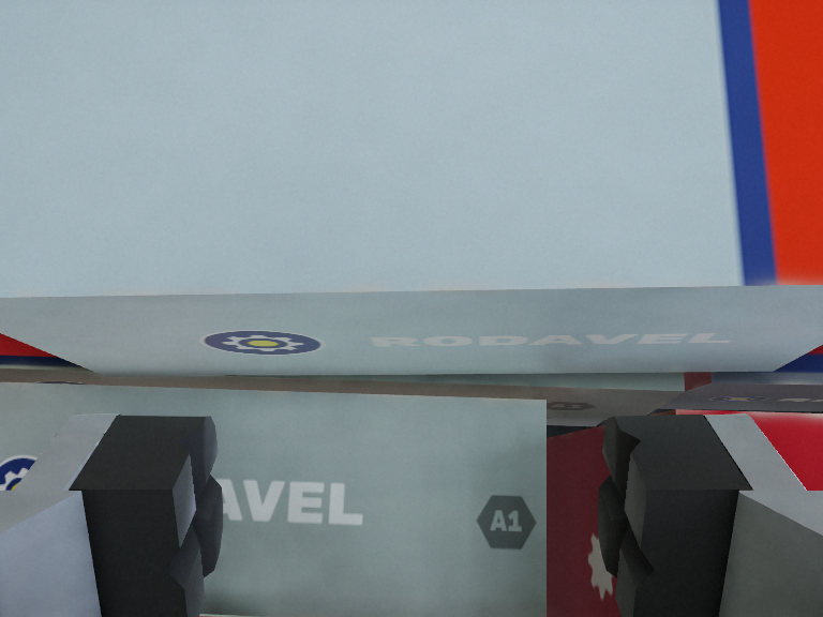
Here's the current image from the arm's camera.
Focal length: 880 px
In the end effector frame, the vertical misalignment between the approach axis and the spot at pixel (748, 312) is 1.1cm up.
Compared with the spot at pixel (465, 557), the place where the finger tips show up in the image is higher.
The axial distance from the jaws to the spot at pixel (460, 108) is 2.6cm.
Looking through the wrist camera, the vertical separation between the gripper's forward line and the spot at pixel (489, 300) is 1.4cm up.
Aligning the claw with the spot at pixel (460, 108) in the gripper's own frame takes 0.6cm right and 3.6cm up.
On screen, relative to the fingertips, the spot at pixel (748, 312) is higher.
